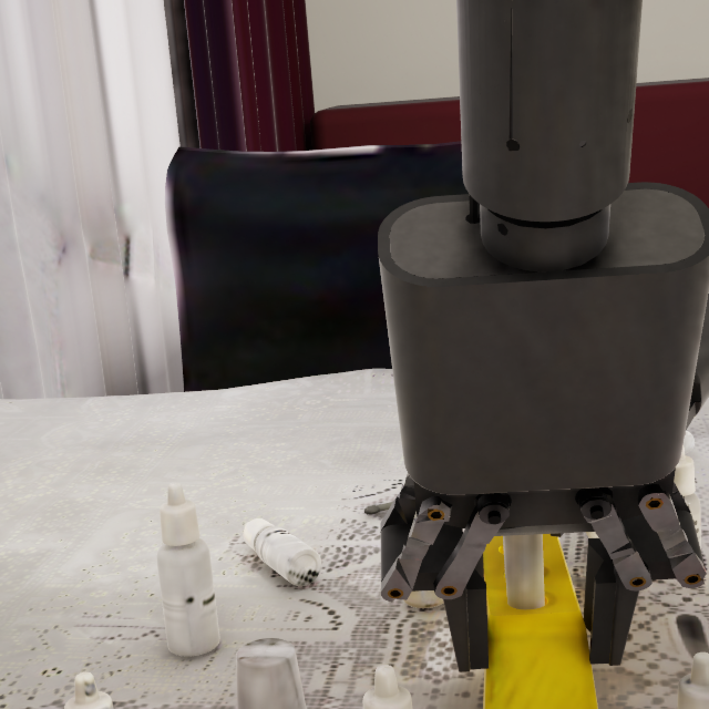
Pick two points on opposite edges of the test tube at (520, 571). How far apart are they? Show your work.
Real span: about 1.6 cm
Edges: (505, 572), (543, 571)
Span in the image = sqrt((543 - 505)^2 + (572 - 571)^2) = 38 px
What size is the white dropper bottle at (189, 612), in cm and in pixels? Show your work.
Real span: about 5.6 cm
Edges: (181, 545), (195, 655)
Span in the image = sqrt((195 - 181)^2 + (655 - 545)^2) = 111 px
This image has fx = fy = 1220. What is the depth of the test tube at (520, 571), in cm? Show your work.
Distance = focal length * real span / span in the image = 1220 * 1.6 / 38 = 51.4 cm
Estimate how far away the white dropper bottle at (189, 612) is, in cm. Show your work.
Distance = focal length * real span / span in the image = 1220 * 5.6 / 111 = 61.5 cm
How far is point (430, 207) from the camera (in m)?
0.372
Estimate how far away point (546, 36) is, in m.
0.290
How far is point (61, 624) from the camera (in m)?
0.640
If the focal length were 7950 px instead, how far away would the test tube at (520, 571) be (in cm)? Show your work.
Distance = focal length * real span / span in the image = 7950 * 1.6 / 38 = 334.7 cm
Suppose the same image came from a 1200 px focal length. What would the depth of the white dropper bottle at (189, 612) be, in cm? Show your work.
Distance = focal length * real span / span in the image = 1200 * 5.6 / 111 = 60.5 cm
